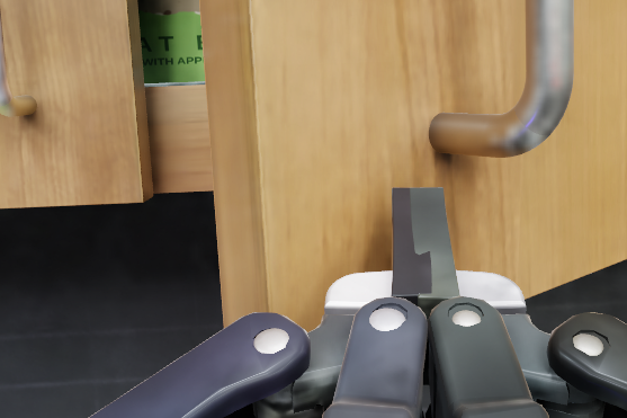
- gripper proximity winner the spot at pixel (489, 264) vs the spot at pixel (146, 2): the spot at pixel (489, 264)
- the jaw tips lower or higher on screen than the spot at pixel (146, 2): lower
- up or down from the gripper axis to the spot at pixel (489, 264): down
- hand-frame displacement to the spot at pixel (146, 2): 0.151 m left, 0.044 m down and 0.297 m forward
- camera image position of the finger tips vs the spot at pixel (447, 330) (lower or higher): higher
